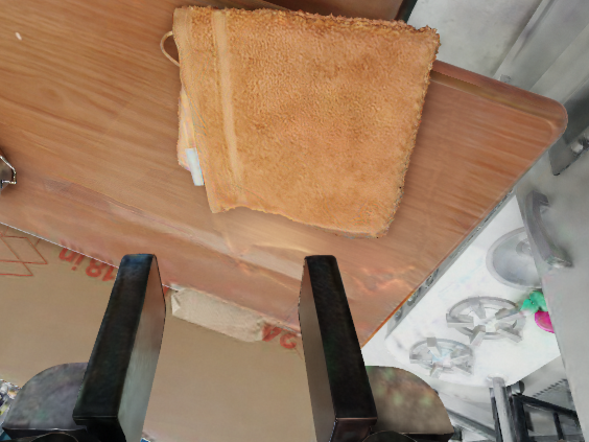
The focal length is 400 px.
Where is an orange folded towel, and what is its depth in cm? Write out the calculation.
Position in the image: (278, 138)
Opposite edges: (179, 92), (415, 136)
Size in pixels = √((415 - 179)² + (136 - 92)²) = 240 px
Real size ≈ 17.9 cm
Depth = focal length × real size / size in pixels = 400 × 17.9 / 240 = 29.8 cm
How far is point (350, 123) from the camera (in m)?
0.291
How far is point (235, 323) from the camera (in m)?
0.503
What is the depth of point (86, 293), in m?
0.508
